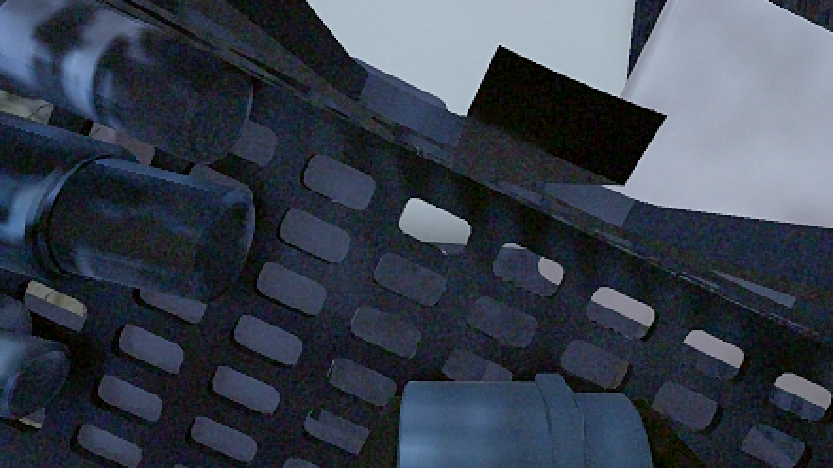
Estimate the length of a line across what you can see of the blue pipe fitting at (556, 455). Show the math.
Actual size: about 5.6 cm
Edge pixels: (397, 455), (651, 455)
Apparent size = 651 - 397 = 254 px
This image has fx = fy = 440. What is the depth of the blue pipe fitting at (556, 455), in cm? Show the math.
Depth = focal length * actual size / apparent size = 440 * 5.6 / 254 = 9.7 cm
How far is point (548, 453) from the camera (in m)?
0.094
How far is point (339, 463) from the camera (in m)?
0.125
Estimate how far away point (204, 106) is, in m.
0.114
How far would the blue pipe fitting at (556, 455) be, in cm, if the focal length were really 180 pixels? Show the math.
Depth = focal length * actual size / apparent size = 180 * 5.6 / 254 = 4.0 cm
